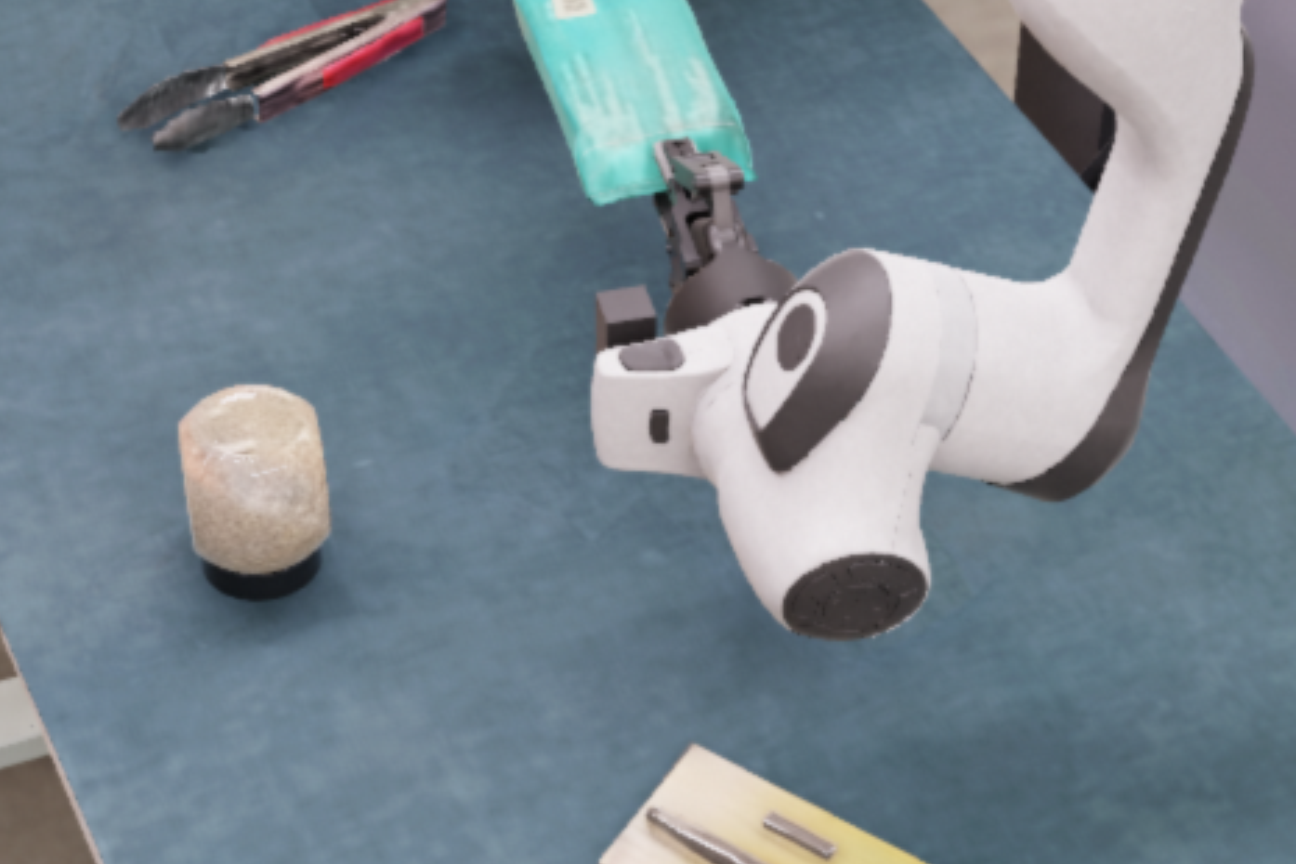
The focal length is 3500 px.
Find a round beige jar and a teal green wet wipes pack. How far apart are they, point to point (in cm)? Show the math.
Round beige jar: pixel (277, 480), depth ≈ 179.5 cm
Teal green wet wipes pack: pixel (639, 57), depth ≈ 192.3 cm
Gap in the image plane ≈ 29.8 cm
Depth gap = 192.3 - 179.5 = 12.8 cm
Straight-line distance = √(gap in the image plane² + depth gap²) = √(29.8² + 12.8²) = 32.4 cm
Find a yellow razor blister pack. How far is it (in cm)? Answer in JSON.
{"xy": [726, 843], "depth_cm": 170.3}
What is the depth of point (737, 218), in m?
1.79
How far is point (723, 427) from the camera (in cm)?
169.4
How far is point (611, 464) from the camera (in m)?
1.75
